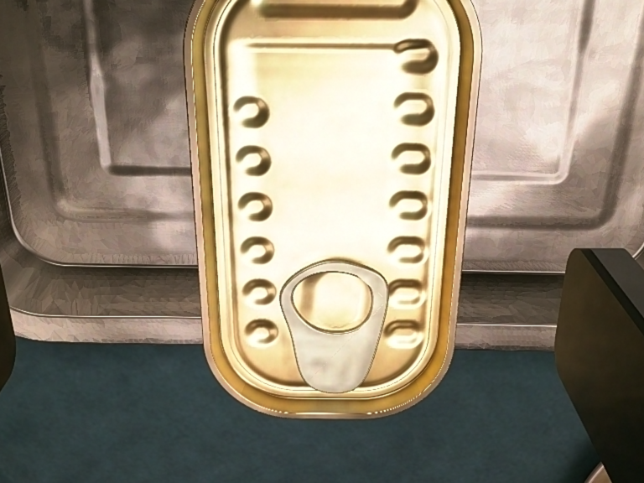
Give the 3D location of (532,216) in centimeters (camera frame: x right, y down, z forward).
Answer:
(6.9, -0.8, 24.4)

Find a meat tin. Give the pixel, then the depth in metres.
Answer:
(355, 159), 0.146 metres

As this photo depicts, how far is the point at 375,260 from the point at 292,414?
4.1 centimetres

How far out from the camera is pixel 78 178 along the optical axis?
23.9 cm

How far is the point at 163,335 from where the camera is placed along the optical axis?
24.6cm

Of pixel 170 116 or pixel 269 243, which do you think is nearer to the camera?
pixel 269 243

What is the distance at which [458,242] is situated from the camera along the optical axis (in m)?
0.148

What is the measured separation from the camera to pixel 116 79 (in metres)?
0.226

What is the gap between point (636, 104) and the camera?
8.98 inches

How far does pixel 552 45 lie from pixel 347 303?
0.114 m

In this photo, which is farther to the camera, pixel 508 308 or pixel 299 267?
pixel 508 308

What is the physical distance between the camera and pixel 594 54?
22.2 centimetres

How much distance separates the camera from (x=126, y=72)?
0.225 m

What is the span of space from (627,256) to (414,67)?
0.181ft

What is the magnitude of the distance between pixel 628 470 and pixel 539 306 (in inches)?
6.38

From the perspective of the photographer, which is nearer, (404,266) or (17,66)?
(404,266)

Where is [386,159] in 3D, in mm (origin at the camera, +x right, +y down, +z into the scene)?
(13, -16, 145)

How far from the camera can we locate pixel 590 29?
0.718ft
